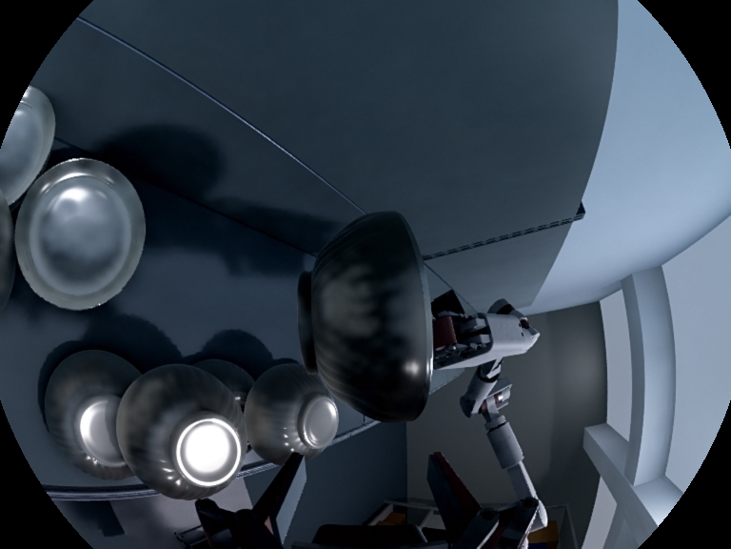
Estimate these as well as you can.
**Question:** Is the grey slotted shelf post at pixel x=582, y=211 out past 10 cm from the camera?
**Answer:** Yes

**Question:** depth of the steel bowl at pixel x=192, y=458
A rough figure will do. Tell me briefly.
**Answer:** Roughly 12 cm.

**Question:** What's the camera depth reading for point x=540, y=75? A rough figure will do. Tell me briefly.
**Answer:** Point x=540, y=75 sits about 13 cm away.

**Question:** What's the distance from my viewpoint to point x=239, y=319? A rough figure will do. Tell me briefly.
**Answer:** Approximately 29 cm.

**Question:** distance the steel bowl at pixel x=192, y=458 and the grey slotted shelf post at pixel x=582, y=211
A rough figure will do. Tell me briefly.
**Answer:** They're about 58 cm apart.

**Question:** Is it point x=266, y=94 or point x=420, y=304 that's farther from the camera? Tell me briefly.
**Answer:** The farther one is point x=266, y=94.

